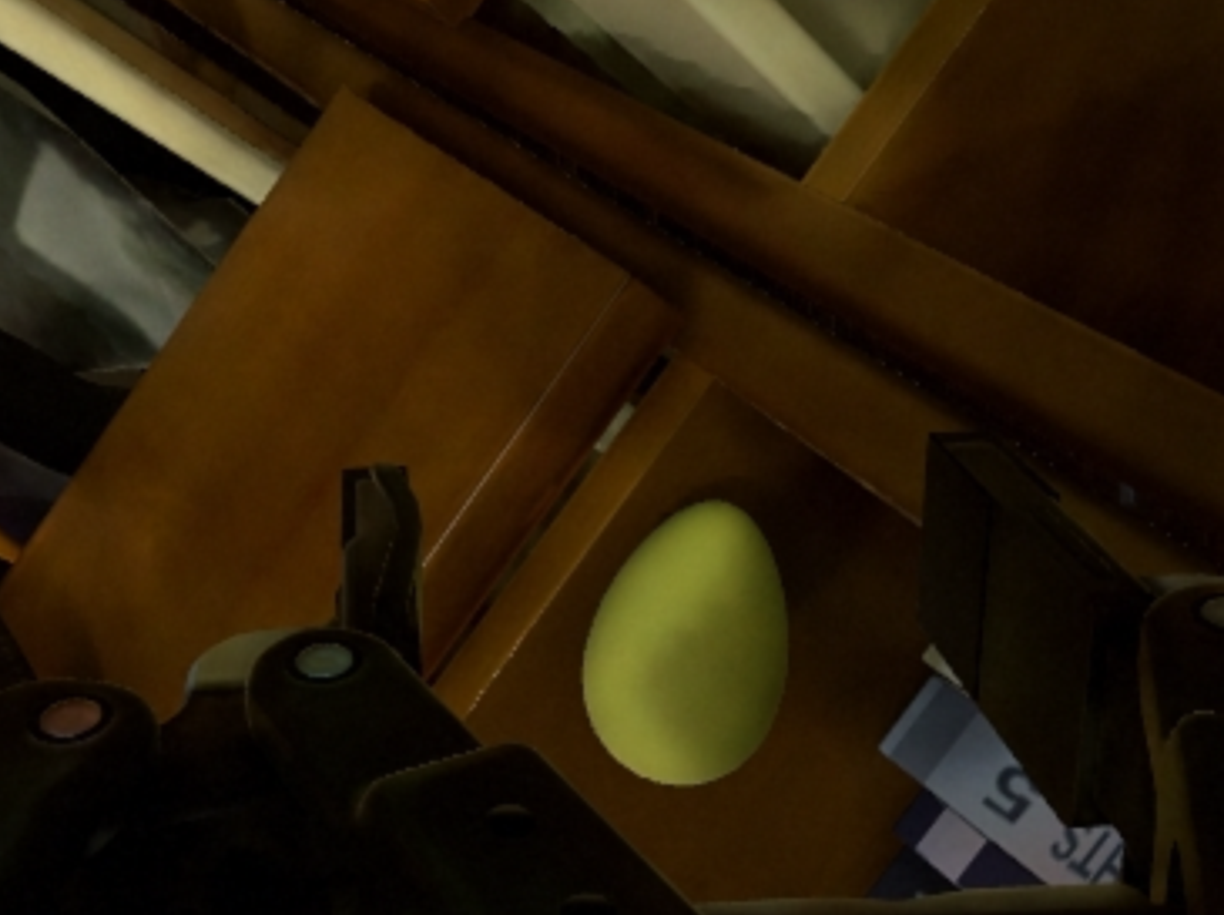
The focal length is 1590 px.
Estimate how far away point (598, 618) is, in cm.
29.4
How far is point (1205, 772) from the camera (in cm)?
9.4
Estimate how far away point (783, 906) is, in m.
0.096
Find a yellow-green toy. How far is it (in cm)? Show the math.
Location: (726, 635)
Edges: (685, 509), (685, 783)
Apparent size = 783 - 509 = 274 px
Real size ≈ 4.9 cm
Depth = focal length × real size / apparent size = 1590 × 4.9 / 274 = 28.4 cm
